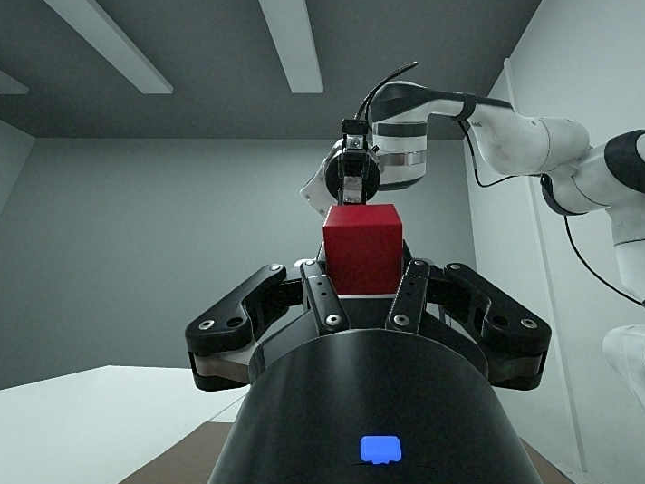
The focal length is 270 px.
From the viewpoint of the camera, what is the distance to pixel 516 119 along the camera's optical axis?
0.412 metres

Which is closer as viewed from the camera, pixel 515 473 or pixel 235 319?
pixel 515 473

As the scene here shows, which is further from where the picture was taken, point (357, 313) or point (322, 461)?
point (357, 313)

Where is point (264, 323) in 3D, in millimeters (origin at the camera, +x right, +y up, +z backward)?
(-25, -40, -151)

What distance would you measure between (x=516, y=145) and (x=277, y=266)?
19.29 inches

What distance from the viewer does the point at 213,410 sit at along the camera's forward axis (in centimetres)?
91.9

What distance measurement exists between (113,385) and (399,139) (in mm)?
1338

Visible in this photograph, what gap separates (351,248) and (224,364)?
0.087 m

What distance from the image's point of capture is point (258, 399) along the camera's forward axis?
0.068 metres

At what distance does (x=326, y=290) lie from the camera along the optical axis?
0.408ft

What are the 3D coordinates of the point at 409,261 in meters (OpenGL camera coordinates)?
(0.055, -0.010, -0.158)

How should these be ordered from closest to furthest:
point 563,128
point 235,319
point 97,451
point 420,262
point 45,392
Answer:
point 235,319
point 420,262
point 563,128
point 97,451
point 45,392

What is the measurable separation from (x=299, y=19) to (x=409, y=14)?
68.2 cm

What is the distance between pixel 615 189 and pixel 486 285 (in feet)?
1.703

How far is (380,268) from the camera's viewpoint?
6.69 inches

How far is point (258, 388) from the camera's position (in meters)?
0.072

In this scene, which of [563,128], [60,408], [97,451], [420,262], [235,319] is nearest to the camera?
[235,319]

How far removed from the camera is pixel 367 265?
0.170 m

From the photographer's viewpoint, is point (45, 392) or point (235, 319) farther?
point (45, 392)

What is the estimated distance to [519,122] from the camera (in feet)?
1.351

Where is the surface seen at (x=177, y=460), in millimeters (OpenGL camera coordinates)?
(-266, -421, -640)

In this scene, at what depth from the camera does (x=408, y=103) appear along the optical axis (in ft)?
1.296

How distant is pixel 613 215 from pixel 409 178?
1.324ft
